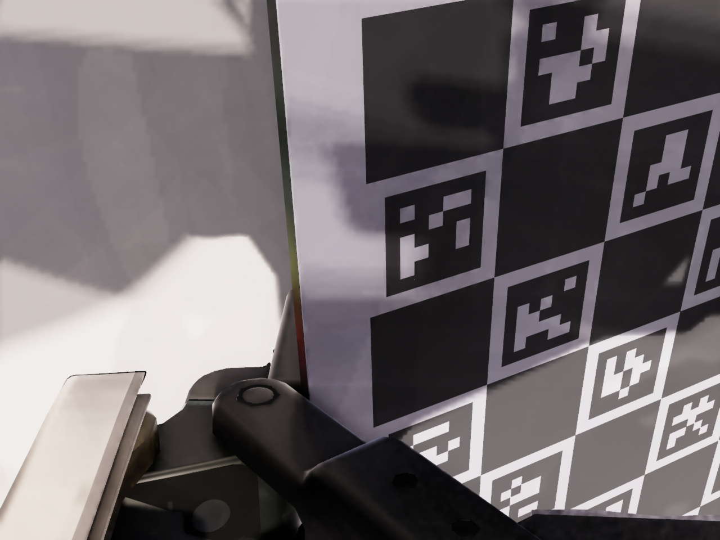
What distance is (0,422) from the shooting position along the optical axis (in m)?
0.185

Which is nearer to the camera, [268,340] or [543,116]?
[543,116]

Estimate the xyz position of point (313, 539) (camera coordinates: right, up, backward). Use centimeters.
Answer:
(-0.5, -3.1, -9.5)

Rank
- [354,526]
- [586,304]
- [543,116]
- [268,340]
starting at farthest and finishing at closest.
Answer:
1. [268,340]
2. [586,304]
3. [543,116]
4. [354,526]

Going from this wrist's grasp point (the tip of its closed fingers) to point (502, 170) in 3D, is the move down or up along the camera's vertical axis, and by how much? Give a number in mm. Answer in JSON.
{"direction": "up", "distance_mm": 21}

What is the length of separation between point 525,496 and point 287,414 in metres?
0.062

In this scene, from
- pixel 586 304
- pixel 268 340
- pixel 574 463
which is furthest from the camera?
pixel 268 340

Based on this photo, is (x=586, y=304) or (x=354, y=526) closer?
(x=354, y=526)

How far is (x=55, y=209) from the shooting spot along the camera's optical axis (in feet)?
0.530

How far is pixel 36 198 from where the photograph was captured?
160 mm

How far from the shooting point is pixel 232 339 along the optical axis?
185 millimetres

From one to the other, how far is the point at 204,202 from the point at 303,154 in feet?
0.247

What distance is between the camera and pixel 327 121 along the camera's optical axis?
0.095 metres

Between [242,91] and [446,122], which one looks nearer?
[446,122]

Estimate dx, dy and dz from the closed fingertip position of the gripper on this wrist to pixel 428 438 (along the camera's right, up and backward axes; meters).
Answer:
(-0.026, -0.018, 0.038)

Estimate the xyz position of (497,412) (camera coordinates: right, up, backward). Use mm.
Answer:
(22, -23, -135)

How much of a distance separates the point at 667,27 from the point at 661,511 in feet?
0.356

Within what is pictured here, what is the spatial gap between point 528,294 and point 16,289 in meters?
0.104

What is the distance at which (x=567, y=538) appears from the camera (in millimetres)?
92

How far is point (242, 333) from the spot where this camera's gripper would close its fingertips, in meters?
0.065

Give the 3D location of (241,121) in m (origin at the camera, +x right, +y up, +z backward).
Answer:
(-0.022, 0.028, -0.159)

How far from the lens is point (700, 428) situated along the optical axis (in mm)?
168

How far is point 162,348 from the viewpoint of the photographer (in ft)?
0.601

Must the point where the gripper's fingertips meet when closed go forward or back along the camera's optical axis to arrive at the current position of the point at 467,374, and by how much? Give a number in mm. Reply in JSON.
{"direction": "back", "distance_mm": 41}

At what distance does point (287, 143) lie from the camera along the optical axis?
9.4 cm

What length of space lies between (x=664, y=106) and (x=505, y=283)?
1.32 inches

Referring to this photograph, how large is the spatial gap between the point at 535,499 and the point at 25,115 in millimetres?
116
